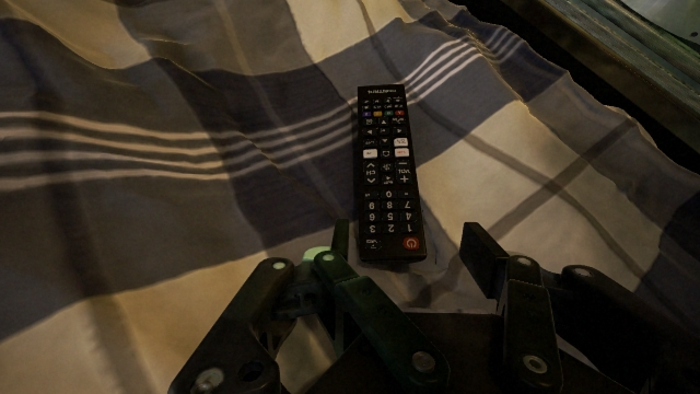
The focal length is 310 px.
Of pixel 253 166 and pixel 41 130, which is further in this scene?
pixel 253 166

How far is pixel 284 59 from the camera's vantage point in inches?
11.50

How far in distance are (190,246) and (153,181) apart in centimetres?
4.2

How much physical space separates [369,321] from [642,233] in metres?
0.272

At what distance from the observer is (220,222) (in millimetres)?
180

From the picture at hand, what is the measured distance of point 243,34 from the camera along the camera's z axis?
27.4 centimetres

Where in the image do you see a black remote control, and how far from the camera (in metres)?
(388, 119), 0.250 metres

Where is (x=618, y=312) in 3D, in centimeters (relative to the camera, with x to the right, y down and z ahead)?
(8.5, 3.7, 9.8)

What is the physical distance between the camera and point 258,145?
228 mm

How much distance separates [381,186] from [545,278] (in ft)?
0.387

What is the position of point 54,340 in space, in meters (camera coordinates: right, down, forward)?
(-0.106, 0.052, 0.111)

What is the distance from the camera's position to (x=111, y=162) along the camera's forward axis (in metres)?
0.153

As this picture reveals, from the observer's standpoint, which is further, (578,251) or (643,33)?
(643,33)

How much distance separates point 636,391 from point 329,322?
0.097 m

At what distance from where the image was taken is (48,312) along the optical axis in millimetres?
112

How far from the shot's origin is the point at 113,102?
16.4 centimetres

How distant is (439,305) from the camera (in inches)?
7.59

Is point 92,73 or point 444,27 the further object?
point 444,27
